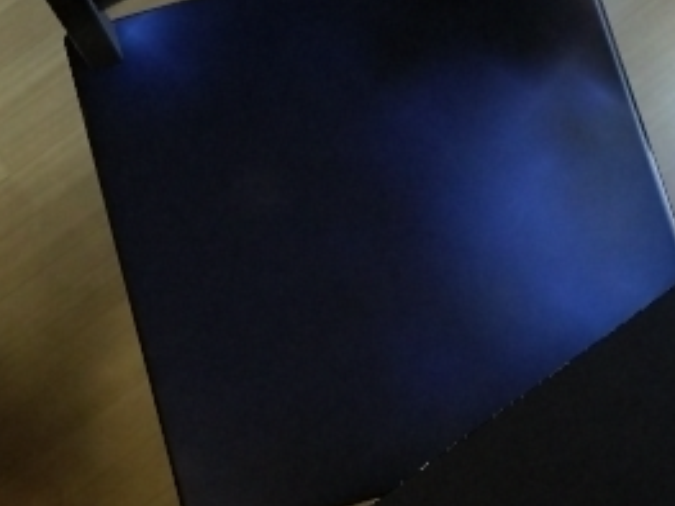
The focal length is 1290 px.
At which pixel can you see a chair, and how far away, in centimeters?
(396, 242), 99.1 centimeters

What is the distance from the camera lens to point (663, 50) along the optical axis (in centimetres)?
148.7

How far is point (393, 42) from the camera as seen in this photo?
39.93 inches

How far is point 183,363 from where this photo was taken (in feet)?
3.229

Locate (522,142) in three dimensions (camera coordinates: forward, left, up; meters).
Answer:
(0.999, -0.144, 0.086)

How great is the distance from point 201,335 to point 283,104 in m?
0.191

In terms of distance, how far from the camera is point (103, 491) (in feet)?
4.705

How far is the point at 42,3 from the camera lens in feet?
5.021

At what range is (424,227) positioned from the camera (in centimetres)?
99.2

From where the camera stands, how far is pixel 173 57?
101.9cm

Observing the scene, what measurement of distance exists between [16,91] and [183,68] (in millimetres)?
560

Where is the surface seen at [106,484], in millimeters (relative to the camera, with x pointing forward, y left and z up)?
(1435, 255, -254)

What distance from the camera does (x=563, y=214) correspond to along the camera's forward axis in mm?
989

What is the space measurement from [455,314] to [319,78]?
214 mm
